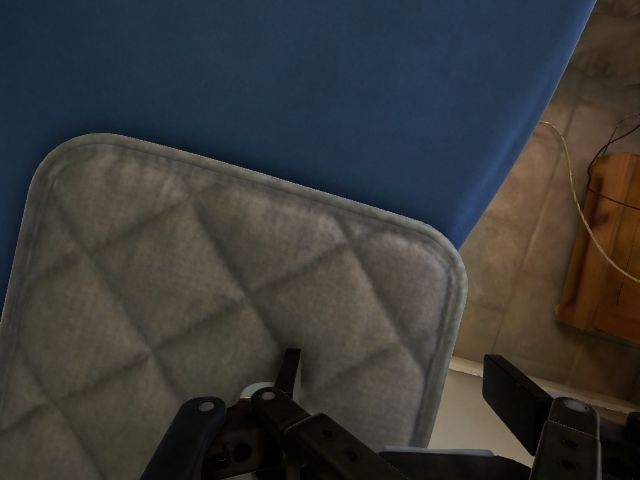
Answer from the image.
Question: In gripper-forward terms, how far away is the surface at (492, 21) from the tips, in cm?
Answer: 0.5 centimeters

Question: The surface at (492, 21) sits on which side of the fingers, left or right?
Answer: right

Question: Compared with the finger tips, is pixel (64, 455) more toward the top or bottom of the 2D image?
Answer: bottom

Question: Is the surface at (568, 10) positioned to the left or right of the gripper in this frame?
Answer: right

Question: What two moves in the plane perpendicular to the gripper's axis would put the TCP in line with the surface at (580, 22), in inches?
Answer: 3.8 inches right, 6.6 inches up

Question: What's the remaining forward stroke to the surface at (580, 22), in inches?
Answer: 0.4 inches

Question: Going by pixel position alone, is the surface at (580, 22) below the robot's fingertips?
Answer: no

